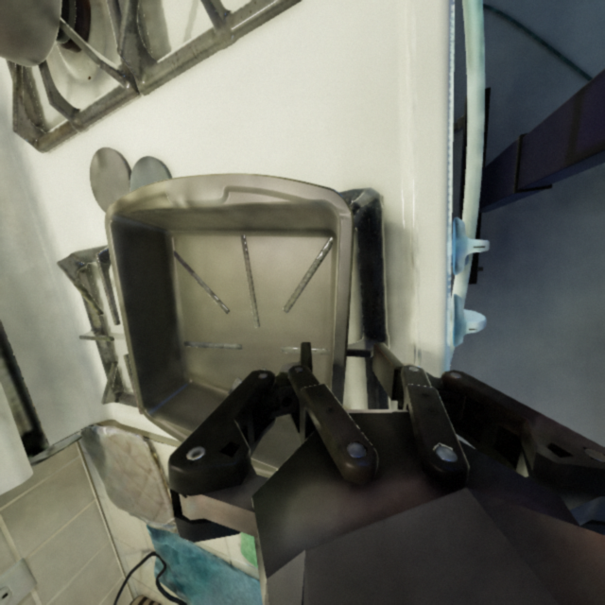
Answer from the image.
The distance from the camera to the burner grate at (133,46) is 21.3 cm.
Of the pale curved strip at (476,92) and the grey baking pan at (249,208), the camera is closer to the grey baking pan.
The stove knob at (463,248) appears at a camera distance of 20.3 cm.
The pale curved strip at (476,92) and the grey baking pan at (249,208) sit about 31.2 cm from each other.
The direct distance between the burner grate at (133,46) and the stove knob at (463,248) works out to 35.8 cm.
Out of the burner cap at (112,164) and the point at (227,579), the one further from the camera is the point at (227,579).
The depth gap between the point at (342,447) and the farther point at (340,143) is 11.7 cm.
